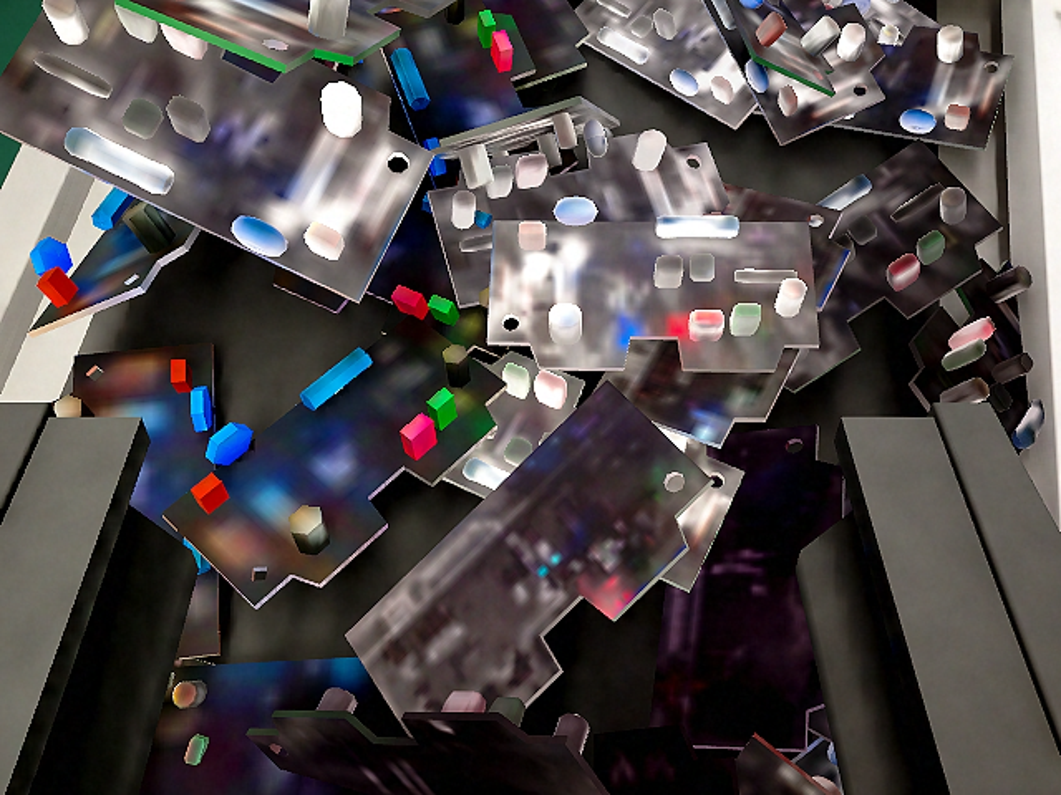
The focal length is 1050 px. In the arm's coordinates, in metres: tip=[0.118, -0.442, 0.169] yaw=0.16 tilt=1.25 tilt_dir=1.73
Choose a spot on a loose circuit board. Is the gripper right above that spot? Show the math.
Loose circuit board: at (300, 207)
Where the gripper would land: (512, 693)
Error right in the image ≈ -0.041 m
Error up in the image ≈ 0.081 m
Image right, in the arm's axes = (cos(yaw), sin(yaw)) = (cos(0.16), sin(0.16)) = (0.987, 0.159)
Image up, in the arm's axes = (-sin(yaw), cos(yaw)) = (-0.159, 0.987)
Move = error right * image right + error up * image up = -0.041 * (0.987, 0.159) + 0.081 * (-0.159, 0.987) = (-0.053, 0.073) m
Target = tip + move = (0.118, -0.442) + (-0.053, 0.073) = (0.065, -0.369) m
Length of the move = sqrt((-0.053)^2 + 0.073^2) = 0.090 m
Lined up (within 0.02 m)? 0.090 >= 0.02, so no
